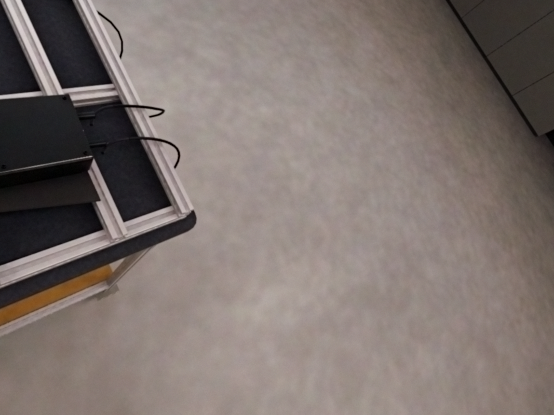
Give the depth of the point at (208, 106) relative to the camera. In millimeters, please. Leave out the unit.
1524
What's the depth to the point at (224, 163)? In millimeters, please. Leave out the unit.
1464
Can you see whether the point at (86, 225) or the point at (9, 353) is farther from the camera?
point at (9, 353)
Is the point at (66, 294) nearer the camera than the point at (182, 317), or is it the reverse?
point at (66, 294)
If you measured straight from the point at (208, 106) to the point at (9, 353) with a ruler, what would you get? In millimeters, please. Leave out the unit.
1070
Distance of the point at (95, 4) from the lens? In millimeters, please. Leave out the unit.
1395
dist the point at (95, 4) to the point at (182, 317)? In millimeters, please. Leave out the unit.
1247
